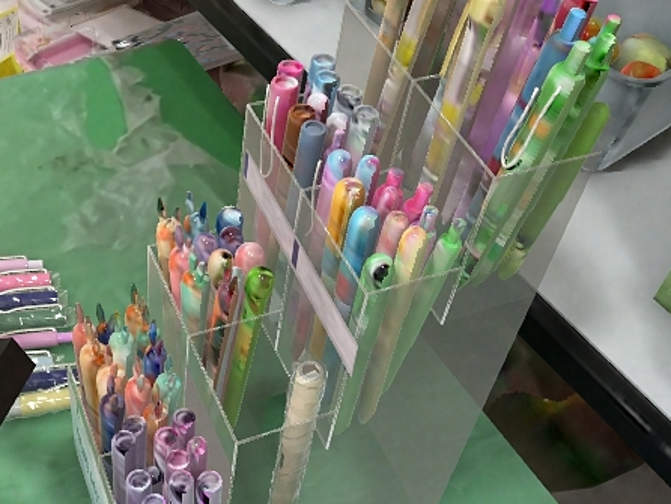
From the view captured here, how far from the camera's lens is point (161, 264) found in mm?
467

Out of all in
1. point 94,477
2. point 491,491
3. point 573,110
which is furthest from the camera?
point 491,491

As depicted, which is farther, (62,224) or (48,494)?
(62,224)

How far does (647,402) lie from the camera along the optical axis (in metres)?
0.481

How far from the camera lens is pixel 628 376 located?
48.7cm

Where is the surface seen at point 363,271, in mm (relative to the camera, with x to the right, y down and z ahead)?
(11, 8, 364)

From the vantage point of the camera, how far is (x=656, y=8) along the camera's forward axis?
0.621 meters

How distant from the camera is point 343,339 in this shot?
38.9 centimetres

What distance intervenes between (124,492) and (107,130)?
424 mm

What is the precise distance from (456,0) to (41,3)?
3.416ft

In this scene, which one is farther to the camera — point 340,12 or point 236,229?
point 340,12

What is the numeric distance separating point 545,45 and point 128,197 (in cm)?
47.9

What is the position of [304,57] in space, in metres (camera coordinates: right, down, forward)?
(-0.022, -0.137, 0.638)

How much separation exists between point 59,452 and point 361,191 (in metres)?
0.323

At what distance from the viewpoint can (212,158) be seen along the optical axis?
796 millimetres

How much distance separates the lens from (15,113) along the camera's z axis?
79.9cm

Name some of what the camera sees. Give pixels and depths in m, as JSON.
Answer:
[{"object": "pen", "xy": [459, 94], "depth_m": 0.364}]

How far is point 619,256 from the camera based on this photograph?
54.8 centimetres
